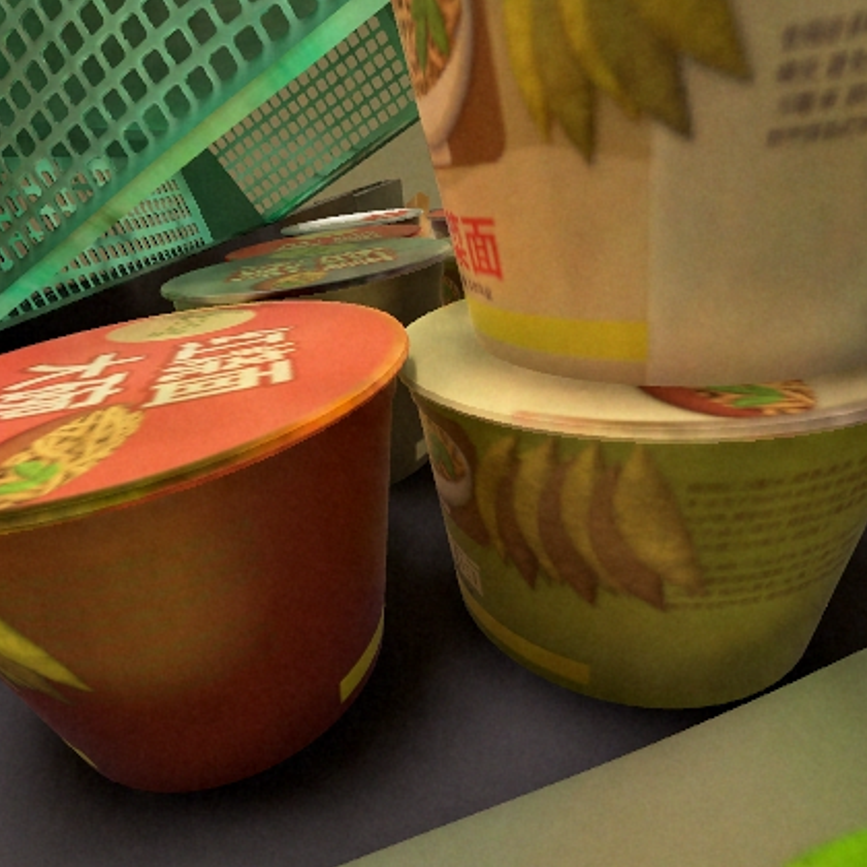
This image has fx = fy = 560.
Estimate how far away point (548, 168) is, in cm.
10.7
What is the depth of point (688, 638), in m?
0.14
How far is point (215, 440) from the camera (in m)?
0.10
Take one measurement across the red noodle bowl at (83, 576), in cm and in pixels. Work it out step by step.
True span ≈ 14.0 cm
Edges: (80, 332), (157, 792)
Apparent span = √((157 − 80)² + (792 − 332)²) = 466 px
